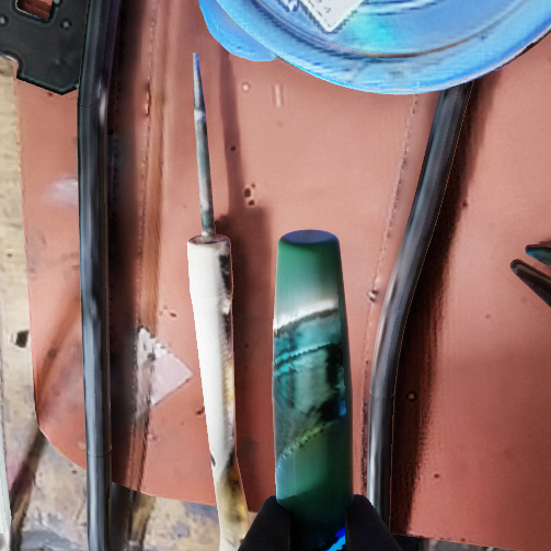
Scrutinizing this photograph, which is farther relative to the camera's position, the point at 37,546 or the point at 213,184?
the point at 37,546

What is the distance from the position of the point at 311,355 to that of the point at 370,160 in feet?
0.204

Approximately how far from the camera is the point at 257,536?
0.092 metres

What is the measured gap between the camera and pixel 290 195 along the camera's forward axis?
0.148 metres

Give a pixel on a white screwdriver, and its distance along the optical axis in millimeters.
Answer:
(226, 469), 160 millimeters

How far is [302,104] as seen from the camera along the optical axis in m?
0.142

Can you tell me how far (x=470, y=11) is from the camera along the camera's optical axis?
11.8cm

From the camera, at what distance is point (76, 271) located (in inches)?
6.37

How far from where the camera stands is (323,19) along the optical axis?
124 mm

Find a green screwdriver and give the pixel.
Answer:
[301, 385]

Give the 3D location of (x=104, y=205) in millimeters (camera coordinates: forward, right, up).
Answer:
(150, -33, 13)

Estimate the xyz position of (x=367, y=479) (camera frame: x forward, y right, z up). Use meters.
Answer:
(0.162, 0.019, -0.043)

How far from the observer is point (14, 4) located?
143 millimetres

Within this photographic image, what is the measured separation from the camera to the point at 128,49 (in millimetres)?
144

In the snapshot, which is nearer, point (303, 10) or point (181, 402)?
point (303, 10)

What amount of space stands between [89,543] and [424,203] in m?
0.112

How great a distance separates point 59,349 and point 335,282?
96mm

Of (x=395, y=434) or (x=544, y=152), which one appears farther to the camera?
(x=395, y=434)

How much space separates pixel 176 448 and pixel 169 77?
0.080 meters

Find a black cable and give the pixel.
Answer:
(403,286)
